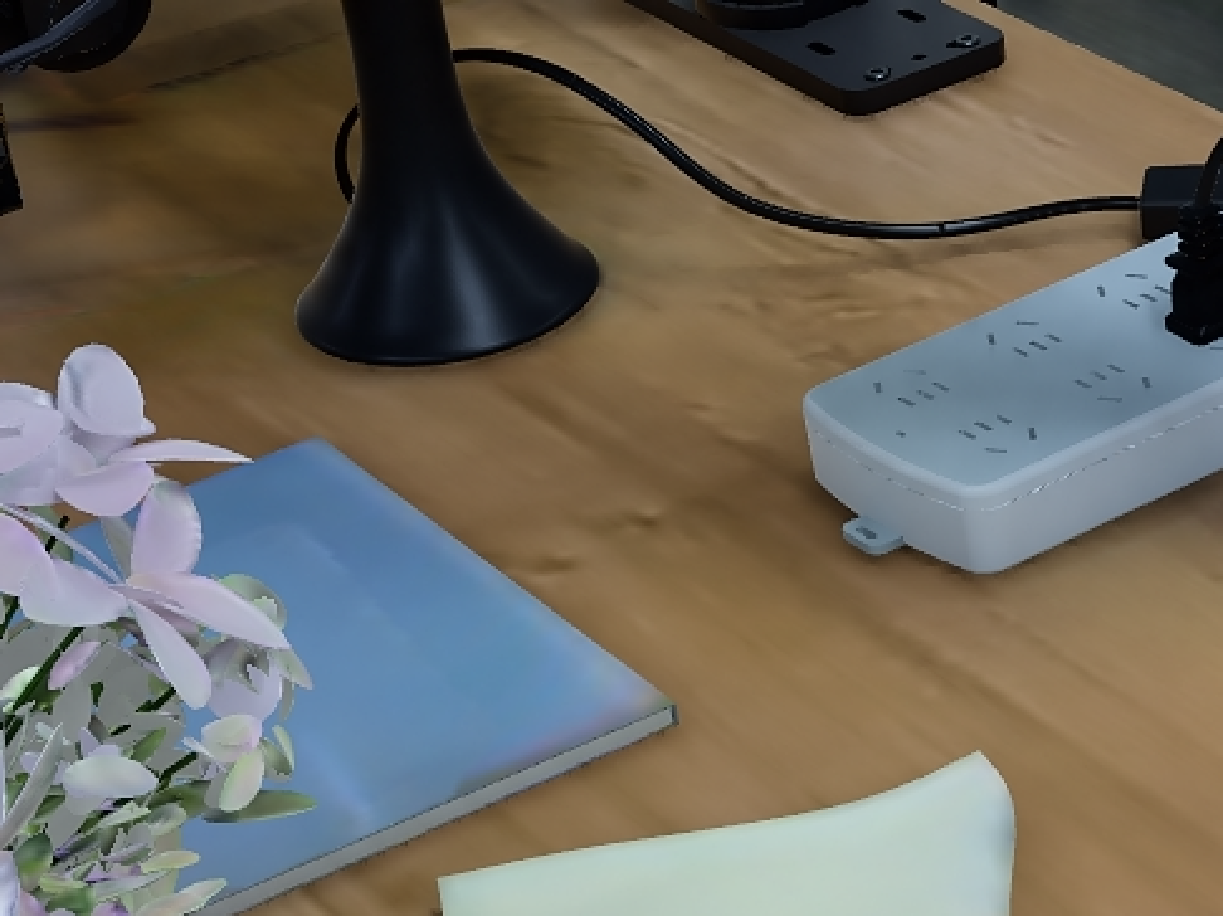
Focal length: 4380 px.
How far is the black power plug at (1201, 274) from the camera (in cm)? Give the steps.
Actual size ≈ 4.2 cm
Edge pixels: (1186, 204), (1216, 339)
Size in the image = √((1216 − 1186)² + (339 − 204)²) = 138 px
Distance from the camera = focal length × actual size ÷ size in the image = 4380 × 4.2 ÷ 138 = 133.3 cm
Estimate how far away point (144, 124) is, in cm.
164.4
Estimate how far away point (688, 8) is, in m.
1.648
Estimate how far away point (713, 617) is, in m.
1.265
